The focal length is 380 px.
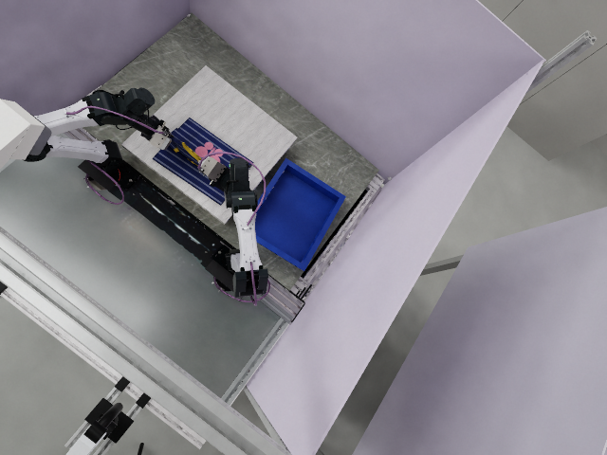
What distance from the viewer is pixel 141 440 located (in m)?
1.91

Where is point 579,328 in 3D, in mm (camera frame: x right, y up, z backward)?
(711, -261, -975)

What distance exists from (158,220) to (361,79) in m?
0.93

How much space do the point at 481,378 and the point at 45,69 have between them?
1727 mm

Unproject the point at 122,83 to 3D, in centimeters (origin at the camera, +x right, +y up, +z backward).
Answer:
(-73.8, 58.7, -154.1)

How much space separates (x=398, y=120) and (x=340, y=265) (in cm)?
59.5

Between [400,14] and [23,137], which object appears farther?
[400,14]

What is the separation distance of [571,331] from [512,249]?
53.8 centimetres

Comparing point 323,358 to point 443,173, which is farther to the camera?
point 443,173

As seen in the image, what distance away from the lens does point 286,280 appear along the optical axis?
1.51 metres

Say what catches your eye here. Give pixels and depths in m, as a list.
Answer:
- tub (278, 229): 1.550 m
- board (262, 149): 1.517 m

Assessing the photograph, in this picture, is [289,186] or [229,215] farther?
[289,186]

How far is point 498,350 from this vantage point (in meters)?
1.17

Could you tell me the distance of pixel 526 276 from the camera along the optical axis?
1296mm

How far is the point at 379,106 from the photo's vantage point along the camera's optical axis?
1.44 m

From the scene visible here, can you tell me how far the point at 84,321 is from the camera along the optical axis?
1.452 feet

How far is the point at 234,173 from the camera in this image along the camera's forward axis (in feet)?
3.70

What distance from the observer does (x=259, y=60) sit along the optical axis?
1.67 meters
